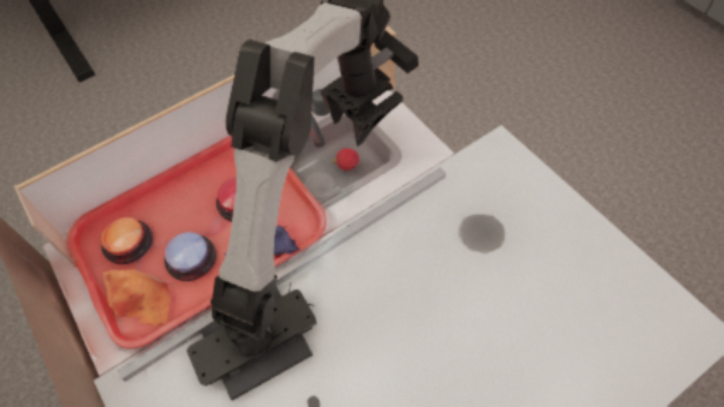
Check whether the distance from the camera to the round red toy near (352, 158) is below 2.1 ft. Answer yes or no. Answer: no
The orange button near (129, 248) — depth? Roughly is fine. Answer: approximately 3 ft
Determine whether the pale blue button near (191, 255) is positioned farther from the camera than the spot at (686, 136). Answer yes or no. Answer: no
Which of the spot at (700, 150) and the orange cloth near (123, 294) is at the front, depth-wise? Answer: the orange cloth near (123, 294)
depth from camera for the spot at (115, 223)
Roughly is fine. Answer: approximately 3 ft
Distance of the spot at (530, 119) from the lens? Roughly is fine. Answer: approximately 7 ft
